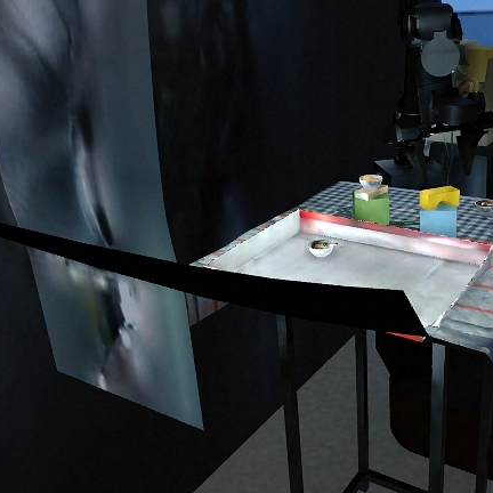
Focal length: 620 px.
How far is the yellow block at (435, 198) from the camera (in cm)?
102.3
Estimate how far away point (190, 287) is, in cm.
43.9
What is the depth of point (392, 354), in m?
1.621
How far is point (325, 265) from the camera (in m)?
0.973
